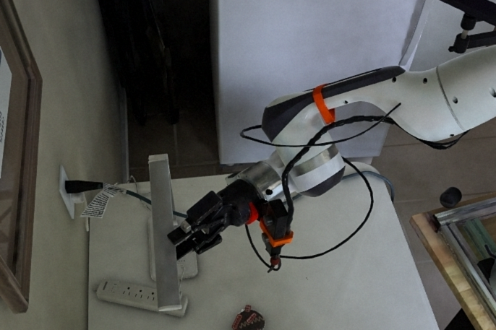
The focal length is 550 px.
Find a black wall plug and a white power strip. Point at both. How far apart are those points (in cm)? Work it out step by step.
Black wall plug: at (77, 187), depth ≈ 118.2 cm
White power strip: at (135, 297), depth ≈ 126.0 cm
Offset across the image ≈ 27.0 cm
Depth offset = 126.0 - 118.2 = 7.8 cm
Total distance = √(offset across the image² + depth offset²) = √(27.0² + 7.8²) = 28.1 cm
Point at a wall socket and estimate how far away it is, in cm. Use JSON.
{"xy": [67, 203], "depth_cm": 118.5}
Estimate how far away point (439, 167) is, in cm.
260.7
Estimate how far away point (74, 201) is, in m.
1.226
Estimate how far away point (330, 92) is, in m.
0.897
